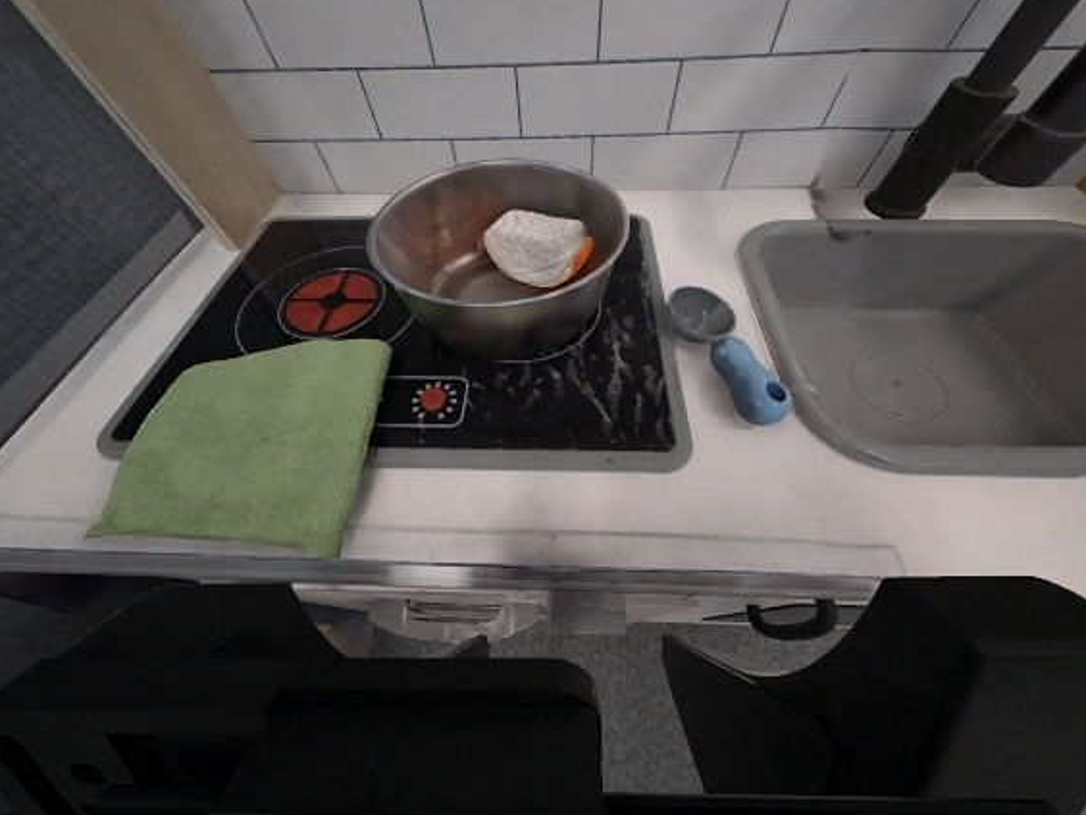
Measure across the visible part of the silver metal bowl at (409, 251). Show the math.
Real span: about 11.8 cm
Edge pixels: (385, 202), (602, 296)
Span in the image = sqrt((602 - 385)^2 + (296 - 202)^2) = 236 px
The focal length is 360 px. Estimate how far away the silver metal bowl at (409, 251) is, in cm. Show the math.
Distance from the camera = focal length * real span / span in the image = 360 * 11.8 / 236 = 18.0 cm
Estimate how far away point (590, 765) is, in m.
0.03
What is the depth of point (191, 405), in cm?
17.0
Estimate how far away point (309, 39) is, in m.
0.21
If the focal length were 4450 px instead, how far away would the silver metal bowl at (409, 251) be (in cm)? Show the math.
Distance from the camera = focal length * real span / span in the image = 4450 * 11.8 / 236 = 222.5 cm
